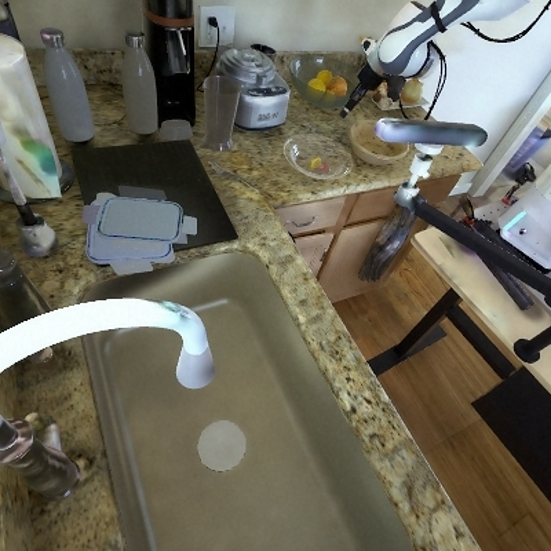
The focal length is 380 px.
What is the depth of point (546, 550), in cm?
151.7
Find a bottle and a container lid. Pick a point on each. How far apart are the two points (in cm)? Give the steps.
Bottle: pixel (61, 88), depth: about 88.7 cm
Container lid: pixel (146, 215), depth: about 89.8 cm
Offset across the image: about 35.2 cm
Depth offset = 89.8 - 88.7 = 1.1 cm
Distance = sqrt(offset across the image^2 + depth offset^2) = sqrt(35.2^2 + 1.1^2) = 35.2 cm
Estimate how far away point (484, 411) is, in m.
1.19
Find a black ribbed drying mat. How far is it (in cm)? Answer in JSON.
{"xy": [97, 171], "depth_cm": 96.6}
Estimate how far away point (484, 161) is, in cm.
278.6
